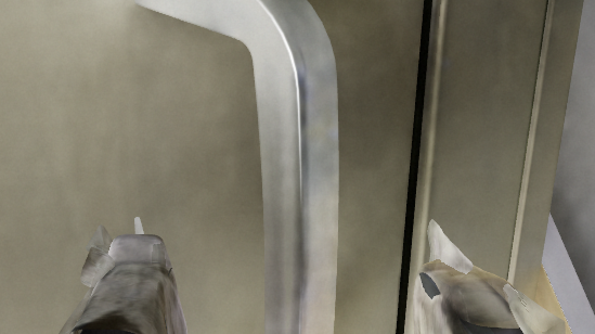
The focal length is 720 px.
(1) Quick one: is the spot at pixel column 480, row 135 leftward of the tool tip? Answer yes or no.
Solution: No.
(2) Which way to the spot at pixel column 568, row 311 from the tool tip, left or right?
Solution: right
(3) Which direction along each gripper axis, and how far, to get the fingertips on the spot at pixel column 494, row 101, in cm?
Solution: 7.1 to the right, then 2.1 up, then 12.5 forward
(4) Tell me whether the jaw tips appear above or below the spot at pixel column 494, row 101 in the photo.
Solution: Below.
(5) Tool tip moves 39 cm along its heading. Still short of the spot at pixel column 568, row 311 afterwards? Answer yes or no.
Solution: No.
